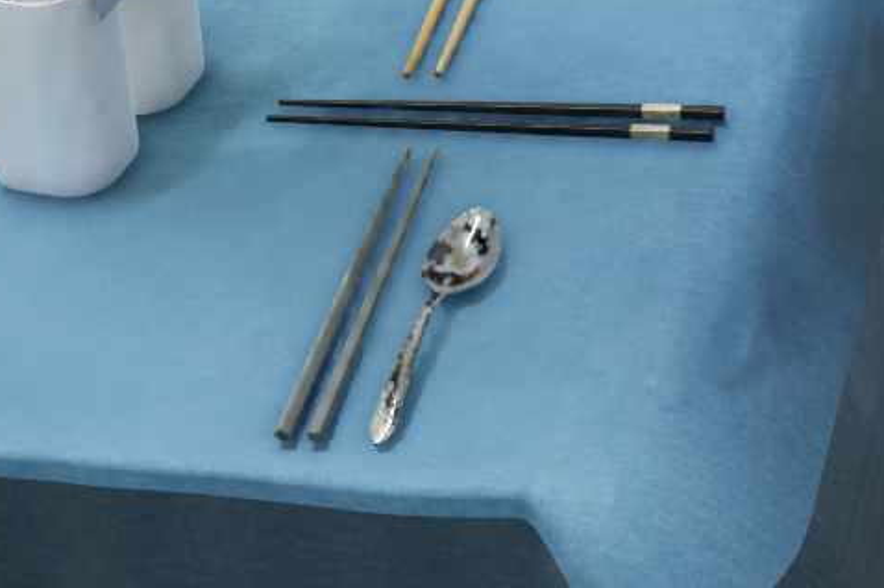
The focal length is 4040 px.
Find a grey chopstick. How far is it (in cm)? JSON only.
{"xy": [341, 367], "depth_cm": 195.1}
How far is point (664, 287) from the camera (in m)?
1.989
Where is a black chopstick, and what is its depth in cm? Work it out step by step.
Location: (672, 132)
Opposite edges: (266, 120), (715, 134)
Span in the image = sqrt((715 - 266)**2 + (134 - 120)**2) = 449 px
True span ~ 24.2 cm
Depth = focal length * true span / span in the image = 4040 * 24.2 / 449 = 217.7 cm
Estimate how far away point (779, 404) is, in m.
1.944
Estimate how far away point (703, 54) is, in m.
2.156
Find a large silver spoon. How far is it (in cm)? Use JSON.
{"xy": [468, 256], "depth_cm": 202.1}
